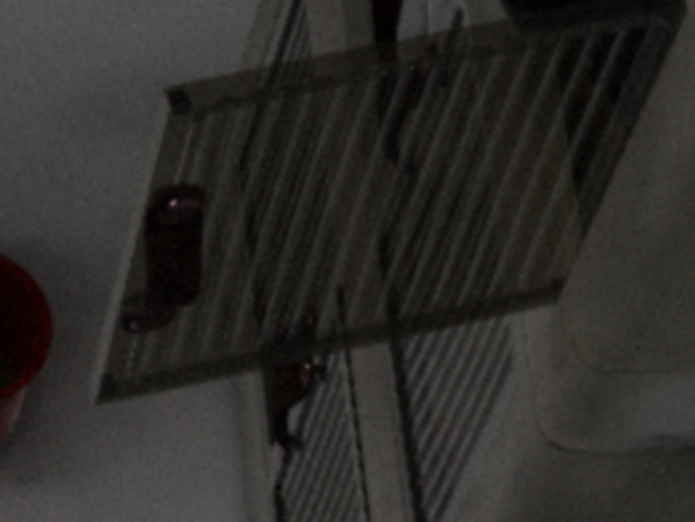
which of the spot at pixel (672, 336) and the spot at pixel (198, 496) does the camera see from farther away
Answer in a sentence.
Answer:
That's the spot at pixel (198, 496).
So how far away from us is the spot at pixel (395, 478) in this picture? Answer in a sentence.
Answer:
It's 184 centimetres away.
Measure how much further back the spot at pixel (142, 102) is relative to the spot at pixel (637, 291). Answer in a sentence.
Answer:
The spot at pixel (142, 102) sits 79 centimetres further back.
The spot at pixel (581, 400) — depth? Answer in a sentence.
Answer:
It's about 157 centimetres away.
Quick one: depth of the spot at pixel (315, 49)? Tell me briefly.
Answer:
201 centimetres or so.
